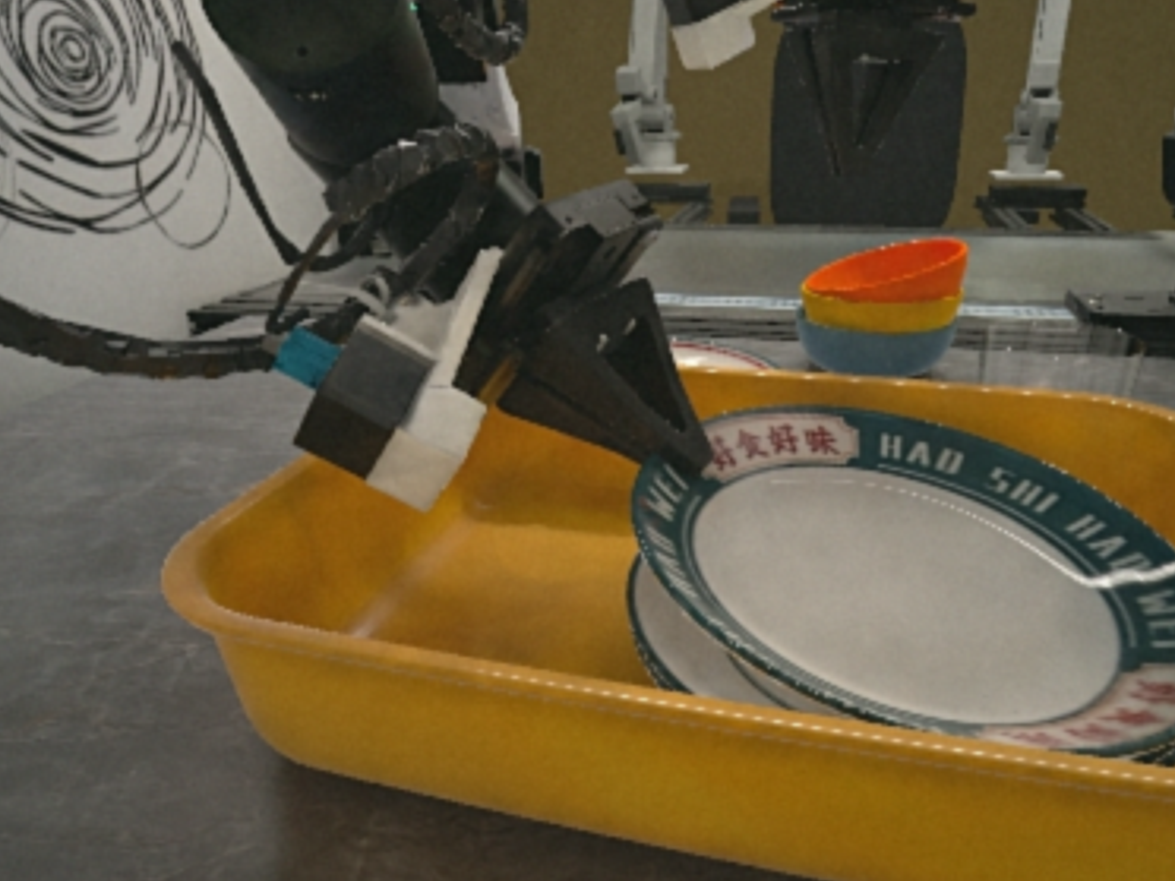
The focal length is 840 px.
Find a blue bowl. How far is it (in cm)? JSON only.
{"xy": [860, 358], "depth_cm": 58.3}
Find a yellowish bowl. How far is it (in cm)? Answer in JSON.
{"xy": [889, 320], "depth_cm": 56.5}
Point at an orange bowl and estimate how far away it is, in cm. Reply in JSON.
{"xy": [930, 276], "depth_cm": 55.4}
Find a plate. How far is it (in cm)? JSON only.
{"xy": [898, 573], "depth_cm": 30.5}
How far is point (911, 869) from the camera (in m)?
0.210
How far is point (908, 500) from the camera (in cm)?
35.2
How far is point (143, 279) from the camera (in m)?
0.780
